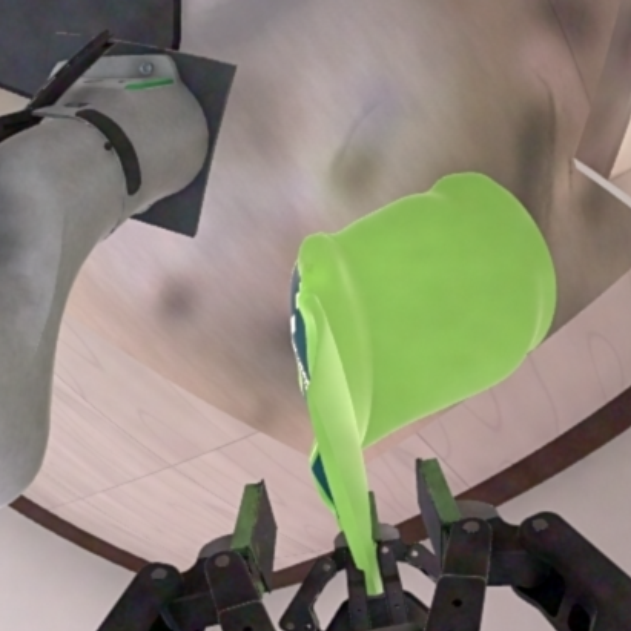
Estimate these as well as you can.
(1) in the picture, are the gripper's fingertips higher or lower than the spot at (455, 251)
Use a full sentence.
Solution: In the picture, the gripper's fingertips appear lower than the spot at (455, 251).
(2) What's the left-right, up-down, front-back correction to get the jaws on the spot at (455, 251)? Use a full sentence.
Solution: To touch the spot at (455, 251), the robot must shift its gripper 11.3 centimeters to the right, 7.4 centimeters up and 22.8 centimeters forward.
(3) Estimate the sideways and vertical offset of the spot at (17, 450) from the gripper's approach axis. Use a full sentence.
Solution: In the gripper's frame, pointing the fingers straight at the spot at (17, 450) calls for a shift of 17.3 centimeters to the left and 1.1 centimeters down.
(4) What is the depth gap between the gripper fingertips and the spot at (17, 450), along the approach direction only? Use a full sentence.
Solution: The along-axis distance from the fingertips to the spot at (17, 450) works out to 2.4 centimeters.
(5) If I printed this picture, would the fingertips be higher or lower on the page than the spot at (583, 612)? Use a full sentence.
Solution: The fingertips are higher in the picture.
